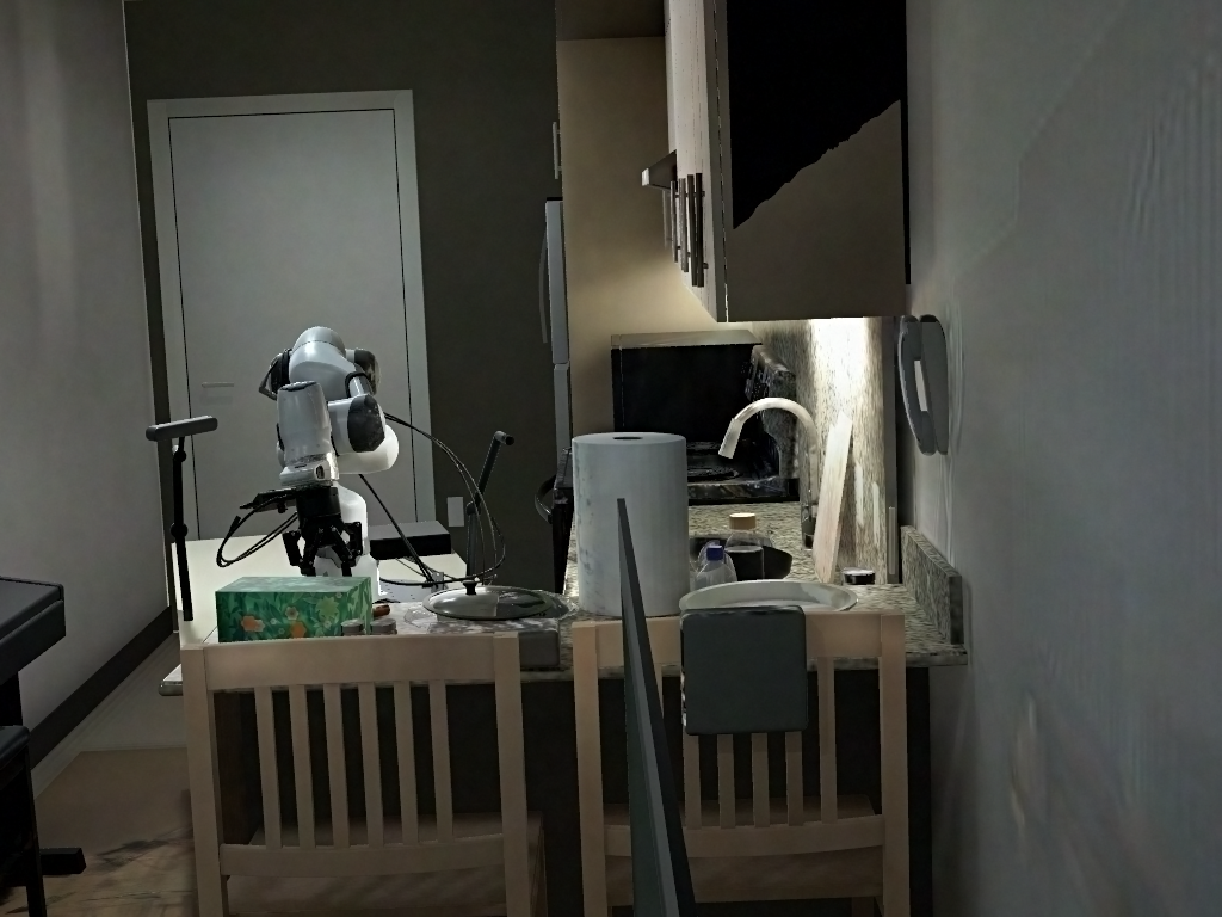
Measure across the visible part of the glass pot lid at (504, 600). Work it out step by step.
Actual size: about 20.0 cm
Edge pixels: (423, 600), (551, 600)
Size in the image = 551 - 423 = 128 px
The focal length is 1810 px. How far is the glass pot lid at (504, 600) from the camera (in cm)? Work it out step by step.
Depth = focal length * actual size / size in the image = 1810 * 20.0 / 128 = 282.8 cm
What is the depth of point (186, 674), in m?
2.520
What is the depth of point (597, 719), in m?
2.548
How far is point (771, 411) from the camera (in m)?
4.685
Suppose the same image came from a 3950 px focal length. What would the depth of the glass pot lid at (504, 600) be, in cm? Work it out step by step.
Depth = focal length * actual size / size in the image = 3950 * 20.0 / 128 = 617.2 cm
